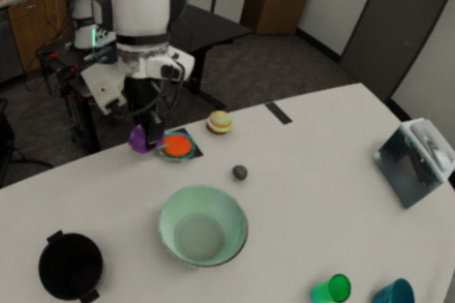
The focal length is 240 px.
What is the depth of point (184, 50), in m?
1.04
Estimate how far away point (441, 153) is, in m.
0.48
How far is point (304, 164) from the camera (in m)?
0.65
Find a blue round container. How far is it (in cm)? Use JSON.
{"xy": [399, 292], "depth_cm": 39.5}
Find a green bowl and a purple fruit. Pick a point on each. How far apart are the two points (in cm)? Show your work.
Green bowl: at (185, 217), depth ≈ 50.0 cm
Purple fruit: at (138, 138), depth ≈ 48.9 cm
Difference across the image ≈ 19.4 cm
Depth difference = 50.0 - 48.9 = 1.1 cm
Distance = sqrt(difference across the image^2 + depth difference^2) = sqrt(19.4^2 + 1.1^2) = 19.4 cm
